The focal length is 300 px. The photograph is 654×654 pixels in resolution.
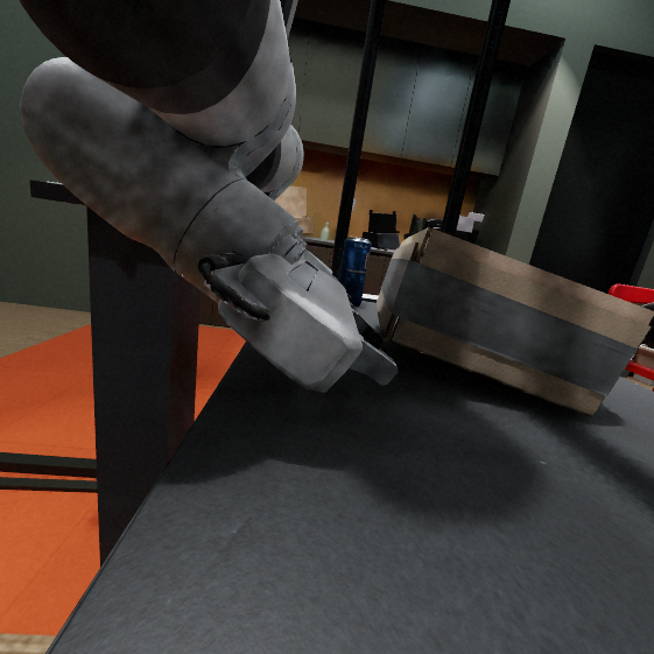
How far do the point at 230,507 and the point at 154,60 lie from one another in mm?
181

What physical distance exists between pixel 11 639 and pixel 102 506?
26.1 cm

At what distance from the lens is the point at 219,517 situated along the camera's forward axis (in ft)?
0.415

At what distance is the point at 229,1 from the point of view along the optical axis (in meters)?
0.099

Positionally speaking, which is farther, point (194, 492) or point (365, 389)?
point (365, 389)

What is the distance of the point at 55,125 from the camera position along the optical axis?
0.167 m

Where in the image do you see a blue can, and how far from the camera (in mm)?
[358,261], 557 mm

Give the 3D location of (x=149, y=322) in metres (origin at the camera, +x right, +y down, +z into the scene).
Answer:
(-0.321, -0.010, 0.531)

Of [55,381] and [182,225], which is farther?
[55,381]

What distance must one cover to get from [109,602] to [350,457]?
0.369 ft

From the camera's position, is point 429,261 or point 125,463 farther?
point 125,463

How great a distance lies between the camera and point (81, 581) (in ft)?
2.279

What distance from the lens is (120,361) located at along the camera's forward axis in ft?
1.800

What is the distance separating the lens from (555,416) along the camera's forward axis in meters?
0.261

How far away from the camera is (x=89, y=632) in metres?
0.088

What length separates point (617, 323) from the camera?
0.777 feet

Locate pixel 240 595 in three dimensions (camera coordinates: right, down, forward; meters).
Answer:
(-0.029, 0.088, 0.102)

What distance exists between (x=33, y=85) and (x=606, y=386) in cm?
45.2
